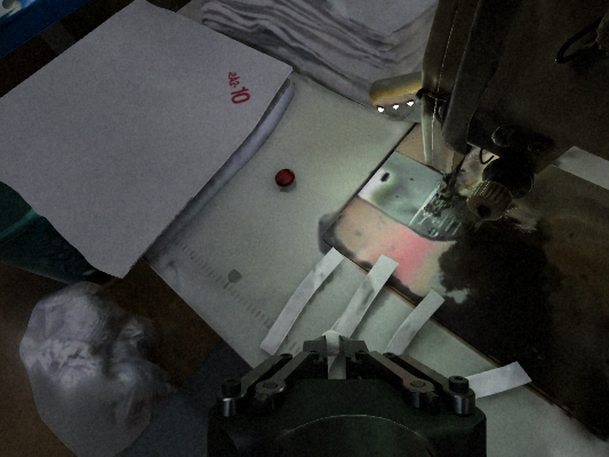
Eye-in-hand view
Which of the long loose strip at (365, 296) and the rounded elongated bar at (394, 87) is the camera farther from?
The long loose strip.

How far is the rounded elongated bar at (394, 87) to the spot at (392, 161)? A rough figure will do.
~11 centimeters.

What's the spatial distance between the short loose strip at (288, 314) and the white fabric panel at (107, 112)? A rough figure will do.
~32 centimeters.

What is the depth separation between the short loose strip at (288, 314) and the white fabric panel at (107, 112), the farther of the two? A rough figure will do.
~13 centimeters.

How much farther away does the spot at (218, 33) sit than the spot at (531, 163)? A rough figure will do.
~28 centimeters.

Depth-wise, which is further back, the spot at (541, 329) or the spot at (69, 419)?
The spot at (69, 419).

